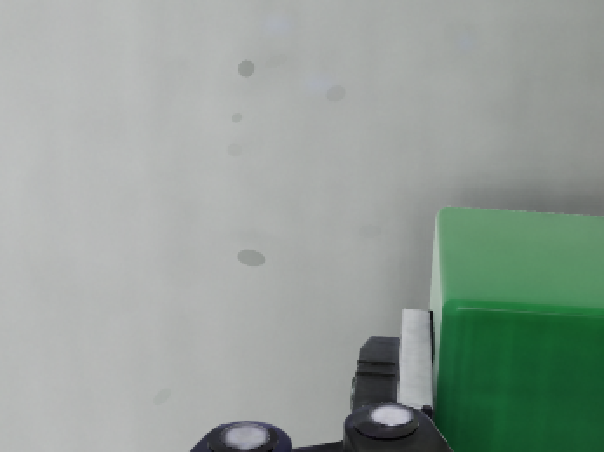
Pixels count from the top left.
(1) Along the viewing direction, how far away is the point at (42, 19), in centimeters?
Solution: About 18.9 cm
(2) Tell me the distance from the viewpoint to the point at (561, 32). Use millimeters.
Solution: About 178 mm
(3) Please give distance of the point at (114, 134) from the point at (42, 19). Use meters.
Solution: About 0.027 m
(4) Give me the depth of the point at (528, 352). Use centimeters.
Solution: About 12.9 cm
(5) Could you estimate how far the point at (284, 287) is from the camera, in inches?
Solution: About 7.9 in
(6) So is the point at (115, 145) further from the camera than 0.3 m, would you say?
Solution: No
